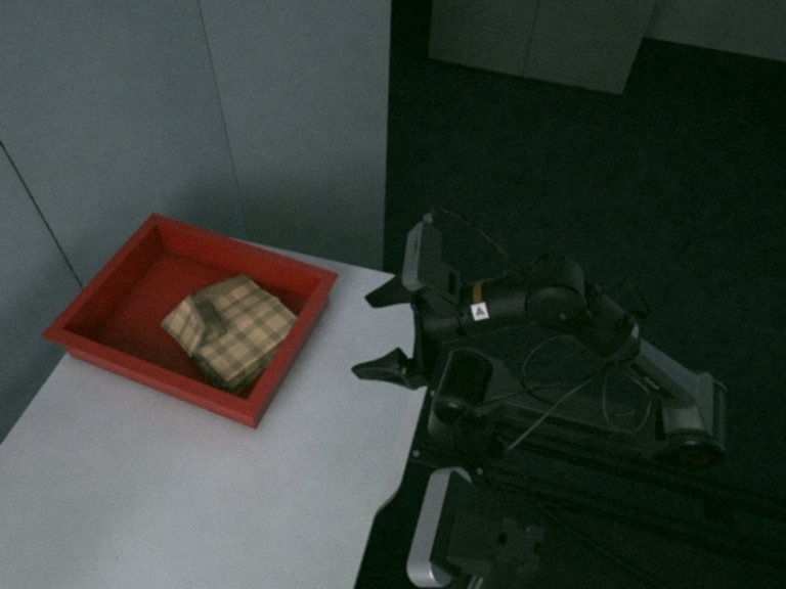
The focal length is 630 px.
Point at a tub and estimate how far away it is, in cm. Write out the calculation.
Location: (154, 288)
Opposite edges: (157, 390), (218, 234)
Apparent size = √((218 − 157)² + (390 − 234)²) = 168 px
Actual size ≈ 29.9 cm
Distance = focal length × actual size ÷ apparent size = 630 × 29.9 ÷ 168 = 112.1 cm
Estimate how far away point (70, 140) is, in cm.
105.1
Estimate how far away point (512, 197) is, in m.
2.439
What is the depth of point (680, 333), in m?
2.060
